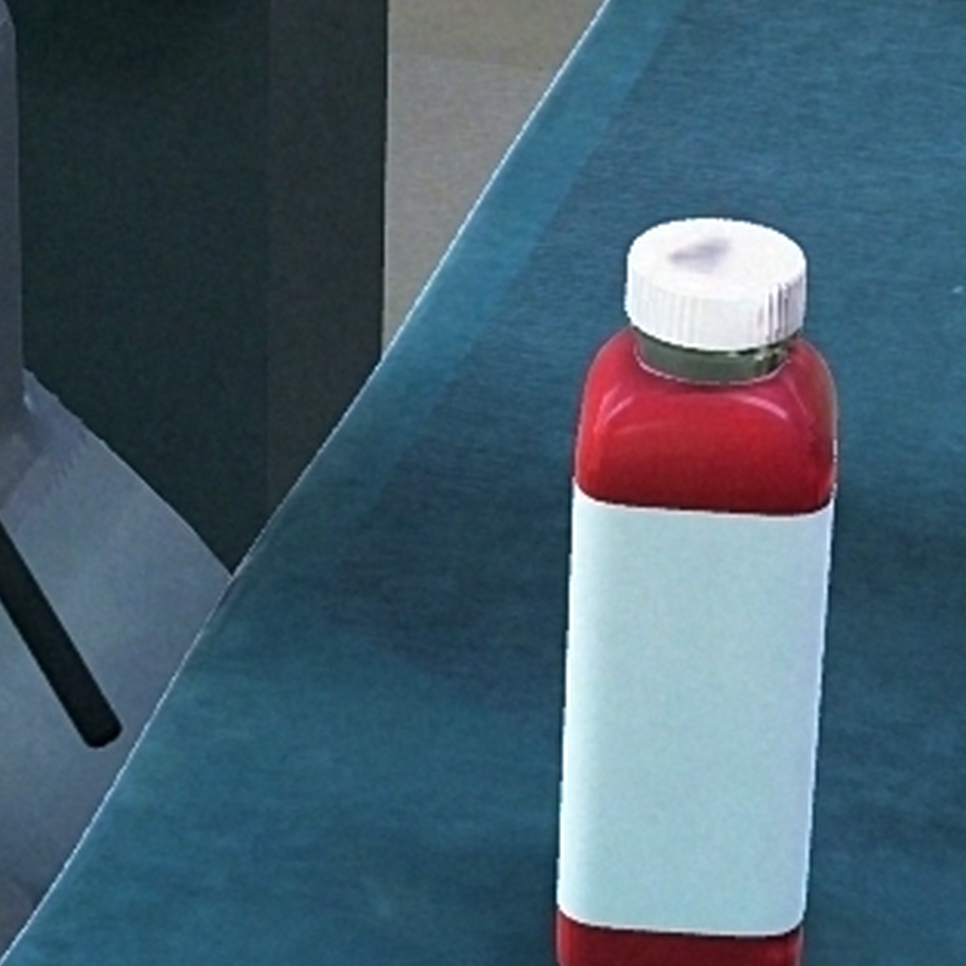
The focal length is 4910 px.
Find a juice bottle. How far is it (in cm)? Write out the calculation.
Location: (742, 493)
Endpoints: (569, 651), (821, 664)
Apparent size = √((821 - 569)² + (664 - 651)²) = 252 px
Real size ≈ 5.7 cm
Distance = focal length × real size / apparent size = 4910 × 5.7 / 252 = 111.1 cm
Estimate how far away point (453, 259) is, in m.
1.501
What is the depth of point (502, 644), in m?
1.298
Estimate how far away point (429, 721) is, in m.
1.260
